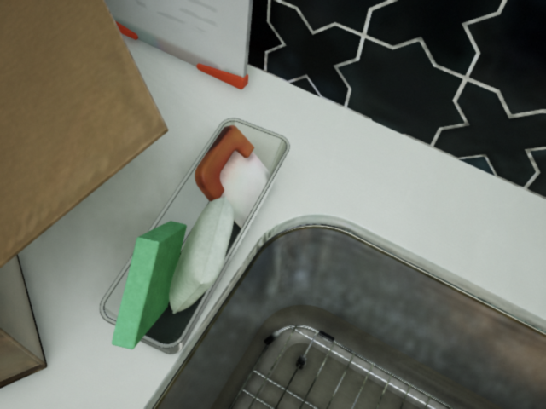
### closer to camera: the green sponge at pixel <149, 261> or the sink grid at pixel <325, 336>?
The green sponge.

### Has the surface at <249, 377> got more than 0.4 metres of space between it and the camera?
Yes.

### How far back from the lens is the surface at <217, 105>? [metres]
Around 0.609 metres.

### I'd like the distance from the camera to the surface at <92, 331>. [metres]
Around 0.463 metres.

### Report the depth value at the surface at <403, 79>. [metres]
Around 0.542 metres.

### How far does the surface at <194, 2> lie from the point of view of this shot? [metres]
Around 0.569 metres.

